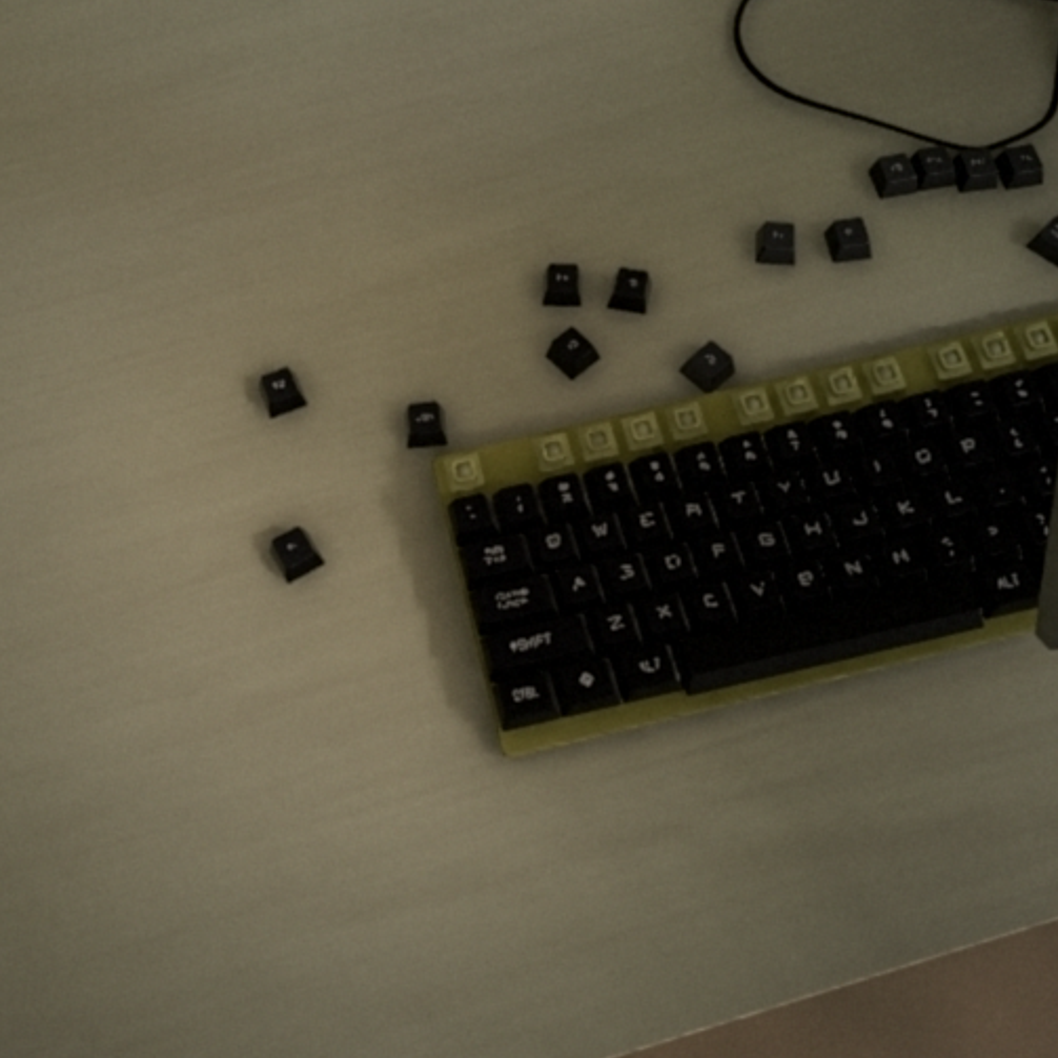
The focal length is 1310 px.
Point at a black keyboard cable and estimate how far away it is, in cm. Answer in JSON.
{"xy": [1042, 123], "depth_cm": 61.7}
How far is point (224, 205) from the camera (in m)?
0.638
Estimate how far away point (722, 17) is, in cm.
66.8
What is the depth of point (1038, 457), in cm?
52.2
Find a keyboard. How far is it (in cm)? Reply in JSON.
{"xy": [682, 617], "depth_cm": 49.9}
